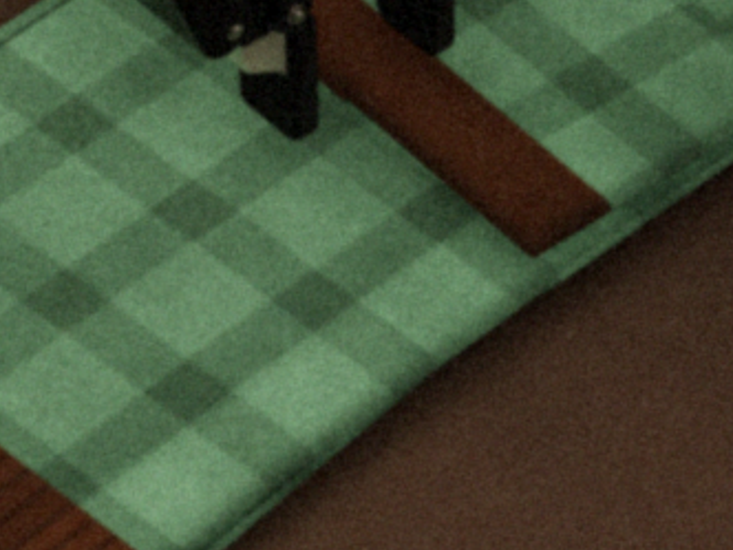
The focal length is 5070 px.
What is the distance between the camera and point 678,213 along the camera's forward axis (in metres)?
1.19

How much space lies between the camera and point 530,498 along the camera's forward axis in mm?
1129

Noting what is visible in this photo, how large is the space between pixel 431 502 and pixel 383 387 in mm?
30

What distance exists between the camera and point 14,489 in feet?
3.67

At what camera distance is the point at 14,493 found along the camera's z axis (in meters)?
1.12

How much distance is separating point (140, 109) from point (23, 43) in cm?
3.7

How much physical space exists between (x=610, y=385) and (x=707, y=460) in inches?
1.22

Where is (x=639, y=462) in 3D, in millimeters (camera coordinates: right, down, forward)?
(61, 42, 1136)

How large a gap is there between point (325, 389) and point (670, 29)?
13.9 cm

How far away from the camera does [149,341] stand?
1149mm

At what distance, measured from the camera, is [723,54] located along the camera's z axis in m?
1.21

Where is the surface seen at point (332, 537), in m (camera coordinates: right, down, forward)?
(-0.008, 0.058, 1.121)

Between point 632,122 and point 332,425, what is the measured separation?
115 millimetres

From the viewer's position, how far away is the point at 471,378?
1.15 meters

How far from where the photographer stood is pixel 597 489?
1130mm

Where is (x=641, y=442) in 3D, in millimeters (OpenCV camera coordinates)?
(62, 38, 1140)

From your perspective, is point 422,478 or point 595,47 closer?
point 422,478

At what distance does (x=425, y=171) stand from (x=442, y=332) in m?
0.05

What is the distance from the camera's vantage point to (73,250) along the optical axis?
116.8 cm
